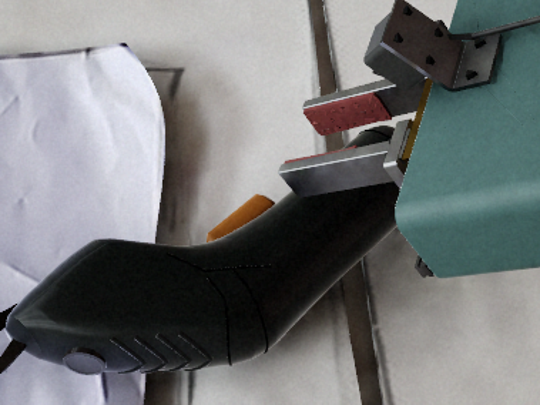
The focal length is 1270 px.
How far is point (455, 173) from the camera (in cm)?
47.3
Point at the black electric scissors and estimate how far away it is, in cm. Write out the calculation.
Location: (89, 317)
Endpoints: (7, 346), (380, 241)
Size in the image = √((380 − 7)² + (346 − 241)²) = 387 px
Actual size ≈ 17.6 cm
Distance = focal length × actual size / size in the image = 1270 × 17.6 / 387 = 57.8 cm
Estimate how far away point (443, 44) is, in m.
0.51
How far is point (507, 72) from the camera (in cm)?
49.7
